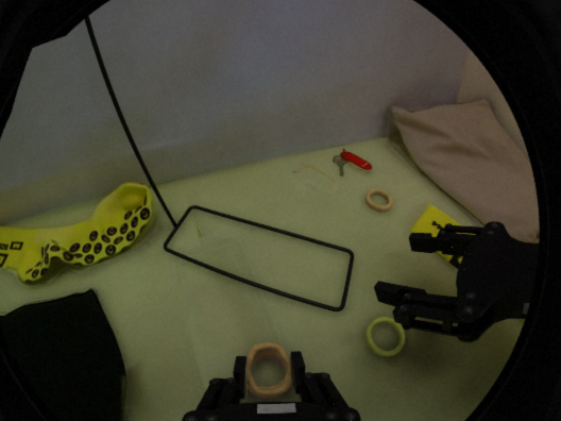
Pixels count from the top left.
Checking the black wire rack seen at (143, 166) against the spot at (498, 181), the farther from the camera turns out to be the spot at (498, 181).
From where the picture was taken, the yellow dotted sock seen at (130, 208) is about 0.305 m away.
The depth at the yellow-green ring seen at (400, 333) is 0.221 m.
The spot at (529, 250) has a depth from the camera of 0.121 m.
The beige ring seen at (276, 390) sits 0.162 m from the camera.
The vector from the beige ring seen at (276, 390) to the yellow dotted sock seen at (130, 208) has a length of 0.267 m.
